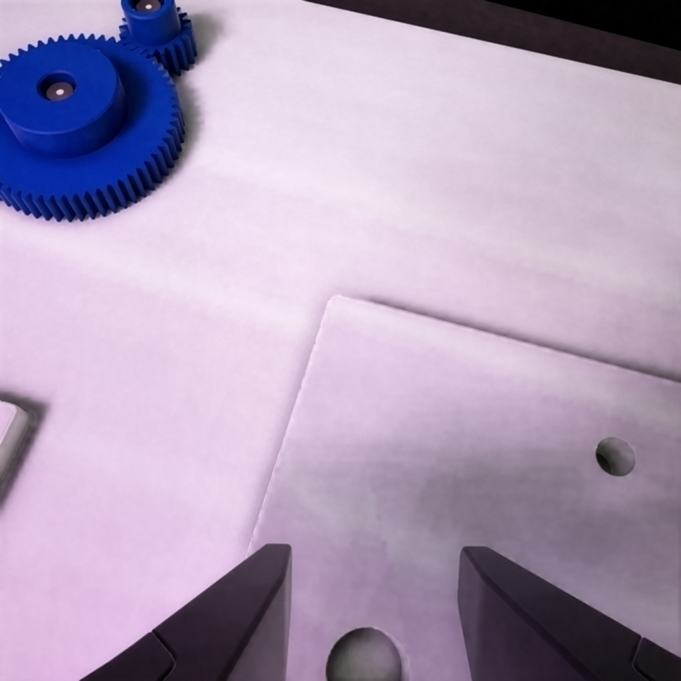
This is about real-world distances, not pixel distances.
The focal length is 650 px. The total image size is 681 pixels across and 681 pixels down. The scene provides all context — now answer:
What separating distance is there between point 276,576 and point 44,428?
102 millimetres

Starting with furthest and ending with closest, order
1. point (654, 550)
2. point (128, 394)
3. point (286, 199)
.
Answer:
point (286, 199) > point (128, 394) > point (654, 550)

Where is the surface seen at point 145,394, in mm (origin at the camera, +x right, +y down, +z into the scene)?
(-50, 14, 168)

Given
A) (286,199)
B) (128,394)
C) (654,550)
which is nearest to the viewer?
(654,550)

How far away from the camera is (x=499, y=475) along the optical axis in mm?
148

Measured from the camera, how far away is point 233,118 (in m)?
0.204

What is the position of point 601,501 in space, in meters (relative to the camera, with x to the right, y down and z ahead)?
(0.059, 0.036, 0.147)

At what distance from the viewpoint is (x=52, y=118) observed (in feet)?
0.579

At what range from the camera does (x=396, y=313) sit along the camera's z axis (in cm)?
16.4

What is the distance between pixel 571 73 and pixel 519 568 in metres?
0.179

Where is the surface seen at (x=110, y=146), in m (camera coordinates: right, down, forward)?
(-0.065, -0.055, 0.186)

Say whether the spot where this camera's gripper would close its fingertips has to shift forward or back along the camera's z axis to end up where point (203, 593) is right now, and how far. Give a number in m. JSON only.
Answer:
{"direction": "back", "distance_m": 0.024}

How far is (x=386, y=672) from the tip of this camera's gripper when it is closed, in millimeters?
54

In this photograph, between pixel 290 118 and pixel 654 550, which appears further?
pixel 290 118

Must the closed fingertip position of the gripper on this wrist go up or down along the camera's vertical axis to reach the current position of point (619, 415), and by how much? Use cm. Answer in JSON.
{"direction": "up", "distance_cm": 2.0}

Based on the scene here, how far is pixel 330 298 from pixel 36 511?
8.7 cm

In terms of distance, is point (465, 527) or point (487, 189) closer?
point (465, 527)

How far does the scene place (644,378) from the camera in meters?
0.158

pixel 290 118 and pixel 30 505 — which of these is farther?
pixel 290 118

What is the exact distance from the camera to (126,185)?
18.3 cm

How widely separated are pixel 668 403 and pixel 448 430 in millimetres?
54

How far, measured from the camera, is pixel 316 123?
0.204m

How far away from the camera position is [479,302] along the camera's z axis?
18.1cm

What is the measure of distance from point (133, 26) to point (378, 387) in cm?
13.3

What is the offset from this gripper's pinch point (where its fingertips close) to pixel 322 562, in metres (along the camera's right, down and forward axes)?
(-0.009, 0.010, 0.036)

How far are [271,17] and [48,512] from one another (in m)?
0.170

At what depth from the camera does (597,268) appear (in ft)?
0.610
